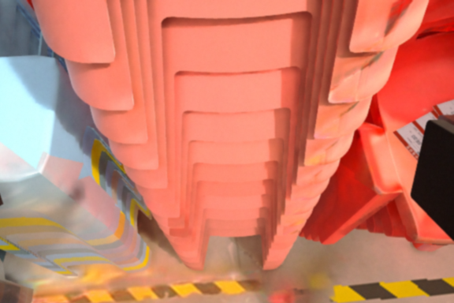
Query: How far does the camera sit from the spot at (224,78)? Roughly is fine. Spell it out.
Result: Forty-one centimetres
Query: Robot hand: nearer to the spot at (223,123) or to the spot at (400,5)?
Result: The spot at (400,5)
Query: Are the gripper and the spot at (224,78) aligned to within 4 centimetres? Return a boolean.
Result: False
